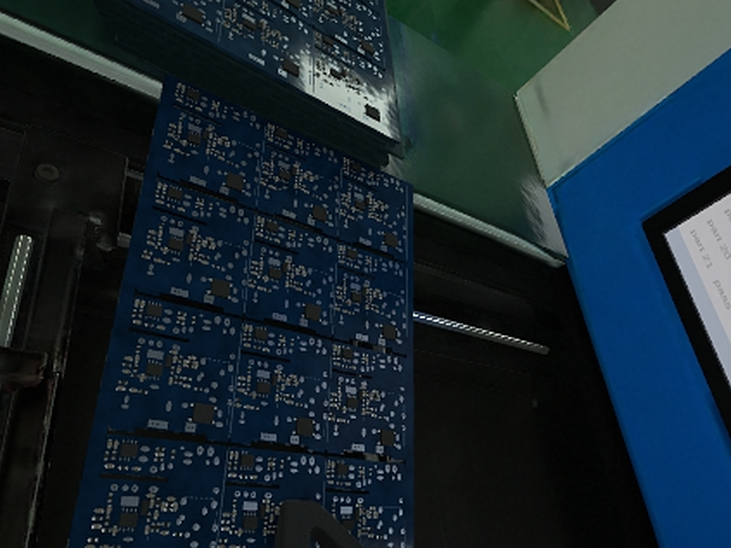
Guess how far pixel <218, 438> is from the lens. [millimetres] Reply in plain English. Judging by eye, pixel <218, 438> is 240 mm from the camera.
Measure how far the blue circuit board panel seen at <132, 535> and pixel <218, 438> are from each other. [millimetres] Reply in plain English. The distance separating the blue circuit board panel seen at <132, 535> and pixel <218, 438> is roughly 41 mm.
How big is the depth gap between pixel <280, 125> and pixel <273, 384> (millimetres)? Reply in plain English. The distance from the camera to pixel <280, 125> exceeds that to pixel <273, 384> by 48 mm.
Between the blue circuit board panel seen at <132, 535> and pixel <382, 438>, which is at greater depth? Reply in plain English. When the blue circuit board panel seen at <132, 535> and pixel <382, 438> are compared by camera distance, the farther is pixel <382, 438>.
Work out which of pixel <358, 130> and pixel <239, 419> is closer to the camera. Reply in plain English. Between pixel <239, 419> and pixel <358, 130>, the nearer to the camera turns out to be pixel <239, 419>.
